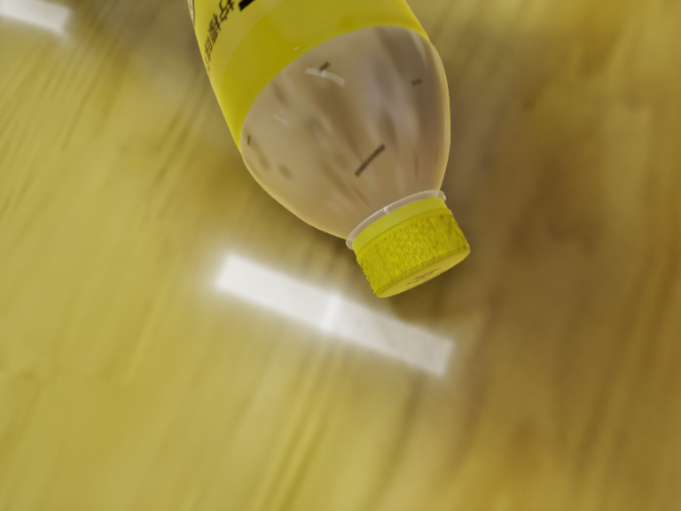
Does the surface at x=34, y=476 fall at a range of less than 300 mm from the camera?
=> Yep.
From where the camera is, is the surface at x=509, y=30 the more distant one compared to the drink bottle located at x=356, y=128?
=> Yep.
Find the depth of the yellow bottle cap located at x=406, y=256. Tell me briefly.
=> Looking through the camera, the yellow bottle cap located at x=406, y=256 is about 105 mm away.
